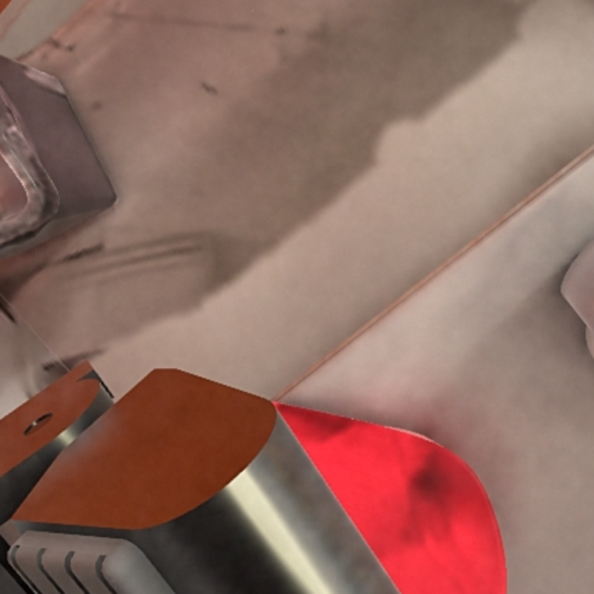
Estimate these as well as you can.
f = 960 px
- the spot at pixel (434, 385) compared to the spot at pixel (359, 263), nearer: the spot at pixel (434, 385)
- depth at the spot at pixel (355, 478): 0.56 m
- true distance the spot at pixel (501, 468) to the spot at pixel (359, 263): 0.80 m
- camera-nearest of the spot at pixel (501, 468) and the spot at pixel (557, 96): the spot at pixel (501, 468)
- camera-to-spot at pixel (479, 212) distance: 1.36 m
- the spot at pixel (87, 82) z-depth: 1.41 m
